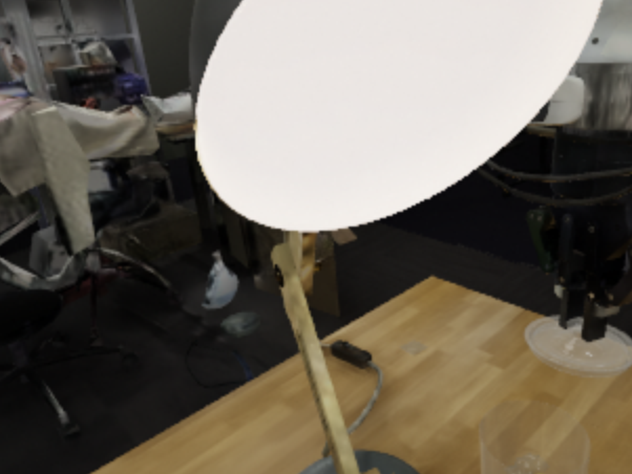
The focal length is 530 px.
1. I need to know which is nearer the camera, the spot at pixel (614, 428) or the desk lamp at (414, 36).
the desk lamp at (414, 36)
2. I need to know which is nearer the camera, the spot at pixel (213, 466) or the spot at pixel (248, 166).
the spot at pixel (248, 166)
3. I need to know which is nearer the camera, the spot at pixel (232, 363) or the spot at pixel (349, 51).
the spot at pixel (349, 51)
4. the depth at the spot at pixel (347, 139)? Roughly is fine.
26cm
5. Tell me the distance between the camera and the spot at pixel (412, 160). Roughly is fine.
26cm
